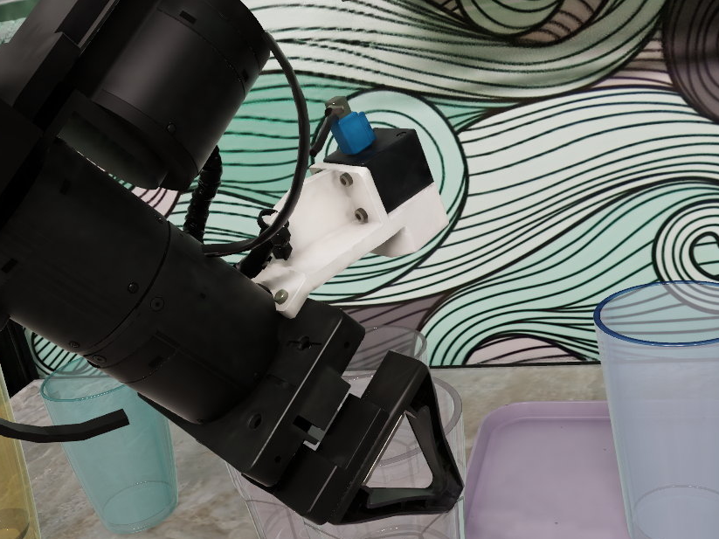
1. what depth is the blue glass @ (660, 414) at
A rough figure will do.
around 42 centimetres
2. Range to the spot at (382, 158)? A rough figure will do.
around 33 centimetres
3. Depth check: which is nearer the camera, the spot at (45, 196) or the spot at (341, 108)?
the spot at (45, 196)
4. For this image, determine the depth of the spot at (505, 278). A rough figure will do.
around 75 centimetres
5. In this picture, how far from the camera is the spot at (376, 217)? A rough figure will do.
around 33 centimetres
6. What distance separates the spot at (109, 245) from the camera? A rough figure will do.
around 26 centimetres
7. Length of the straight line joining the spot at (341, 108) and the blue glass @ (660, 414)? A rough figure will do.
around 23 centimetres
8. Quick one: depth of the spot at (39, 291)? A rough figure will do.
around 25 centimetres
